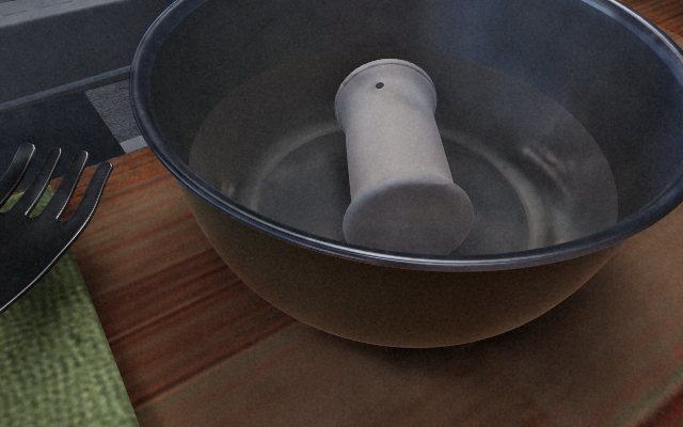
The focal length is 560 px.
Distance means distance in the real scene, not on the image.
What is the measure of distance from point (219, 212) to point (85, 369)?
48mm

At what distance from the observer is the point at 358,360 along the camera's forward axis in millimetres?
124

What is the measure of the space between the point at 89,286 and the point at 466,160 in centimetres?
11.2

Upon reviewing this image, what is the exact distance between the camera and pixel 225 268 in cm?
14.0

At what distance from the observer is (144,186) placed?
0.525 ft

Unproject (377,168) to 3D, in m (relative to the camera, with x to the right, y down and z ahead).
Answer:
(0.008, -0.010, 0.127)

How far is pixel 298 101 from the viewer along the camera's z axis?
6.99 inches

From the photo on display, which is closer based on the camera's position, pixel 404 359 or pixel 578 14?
pixel 404 359

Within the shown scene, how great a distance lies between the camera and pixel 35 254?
0.117 meters

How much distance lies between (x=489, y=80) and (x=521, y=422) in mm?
104

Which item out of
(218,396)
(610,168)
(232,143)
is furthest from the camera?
(232,143)

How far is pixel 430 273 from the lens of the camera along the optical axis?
87mm

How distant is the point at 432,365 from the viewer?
0.404ft

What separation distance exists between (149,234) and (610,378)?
11.7 centimetres

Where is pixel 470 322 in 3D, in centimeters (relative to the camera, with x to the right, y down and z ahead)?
(2.3, 2.0, 10.1)

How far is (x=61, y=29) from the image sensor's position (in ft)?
0.799

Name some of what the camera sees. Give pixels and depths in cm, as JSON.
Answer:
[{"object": "white salt shaker", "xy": [400, 115], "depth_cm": 13.8}, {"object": "fork", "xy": [22, 265], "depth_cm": 11.4}]

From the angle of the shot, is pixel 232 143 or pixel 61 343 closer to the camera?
pixel 61 343
